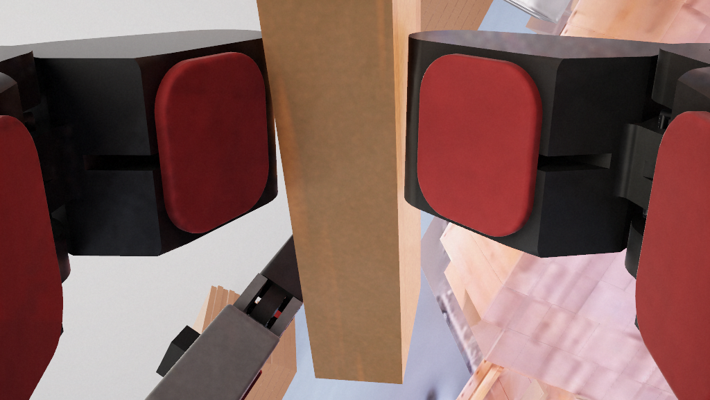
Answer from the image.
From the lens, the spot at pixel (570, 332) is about 24.9 inches away.
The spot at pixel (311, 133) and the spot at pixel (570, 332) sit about 21.8 inches from each other.
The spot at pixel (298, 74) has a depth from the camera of 5.5 inches.
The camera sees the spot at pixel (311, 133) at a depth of 5.8 inches.
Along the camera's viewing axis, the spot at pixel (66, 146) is 4.6 inches out.
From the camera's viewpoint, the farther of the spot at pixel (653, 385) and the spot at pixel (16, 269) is the spot at pixel (653, 385).
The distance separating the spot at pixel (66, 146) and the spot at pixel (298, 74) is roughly 1.9 inches.
